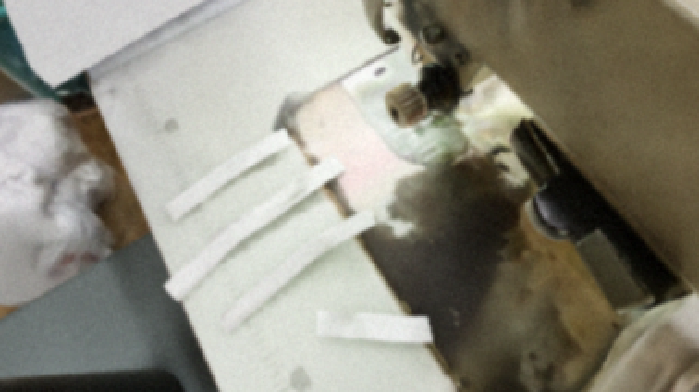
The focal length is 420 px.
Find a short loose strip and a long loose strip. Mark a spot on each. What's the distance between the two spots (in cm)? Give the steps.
Short loose strip: pixel (217, 176), depth ≈ 29.9 cm
Long loose strip: pixel (246, 224), depth ≈ 27.9 cm
Difference in the image plane ≈ 3.9 cm
Depth difference = 29.9 − 27.9 = 2.0 cm
Total distance = √(difference in the image plane² + depth difference²) = √(3.9² + 2.0²) = 4.4 cm
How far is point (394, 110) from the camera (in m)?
0.179
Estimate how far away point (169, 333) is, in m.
0.719
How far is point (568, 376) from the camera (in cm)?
23.4
